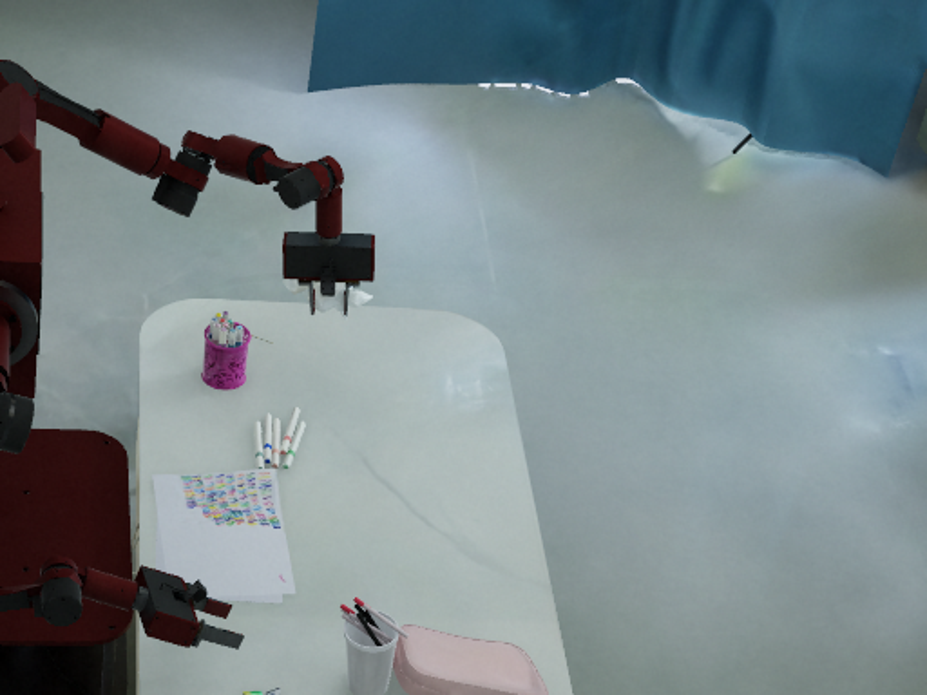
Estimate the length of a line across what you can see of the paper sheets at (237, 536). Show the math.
Real size ≈ 22.2 cm
Edge pixels: (155, 540), (285, 535)
Apparent size = √((285 − 155)² + (540 − 535)²) = 130 px
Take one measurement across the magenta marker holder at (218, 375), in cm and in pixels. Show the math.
Real size ≈ 7.8 cm
Edge pixels: (204, 354), (247, 357)
Apparent size = √((247 − 204)² + (357 − 354)²) = 43 px
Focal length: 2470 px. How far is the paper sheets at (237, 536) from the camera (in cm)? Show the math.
Distance from the camera = focal length × real size / apparent size = 2470 × 22.2 / 130 = 421.8 cm
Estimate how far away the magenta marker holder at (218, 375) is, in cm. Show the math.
Distance from the camera = focal length × real size / apparent size = 2470 × 7.8 / 43 = 448.0 cm
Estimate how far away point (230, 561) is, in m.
4.170
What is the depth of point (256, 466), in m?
4.362
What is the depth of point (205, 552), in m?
4.178
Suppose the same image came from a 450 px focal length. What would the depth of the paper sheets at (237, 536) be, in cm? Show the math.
Distance from the camera = focal length × real size / apparent size = 450 × 22.2 / 130 = 76.8 cm
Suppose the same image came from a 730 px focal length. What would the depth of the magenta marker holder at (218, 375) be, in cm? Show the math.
Distance from the camera = focal length × real size / apparent size = 730 × 7.8 / 43 = 132.4 cm
